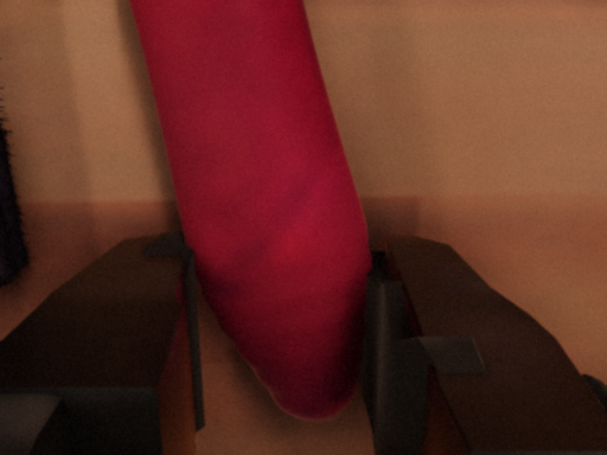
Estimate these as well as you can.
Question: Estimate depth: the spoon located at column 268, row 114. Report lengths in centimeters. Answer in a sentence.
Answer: From the viewpoint of this photo, the spoon located at column 268, row 114 is 6.8 cm away.

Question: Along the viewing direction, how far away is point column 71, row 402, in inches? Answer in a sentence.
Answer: The estimated depth of point column 71, row 402 from the camera is 1.9 in.

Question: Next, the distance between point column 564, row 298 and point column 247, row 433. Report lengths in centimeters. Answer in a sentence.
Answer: In the real scene, point column 564, row 298 and point column 247, row 433 are separated by 6.2 cm, point to point.

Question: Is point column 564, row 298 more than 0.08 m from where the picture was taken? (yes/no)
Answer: Yes.

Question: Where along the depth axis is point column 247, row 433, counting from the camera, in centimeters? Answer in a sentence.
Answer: The camera sees point column 247, row 433 at a depth of 11.2 cm.

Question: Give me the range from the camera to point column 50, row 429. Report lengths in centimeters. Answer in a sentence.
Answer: From the lens, point column 50, row 429 is about 4.6 cm away.

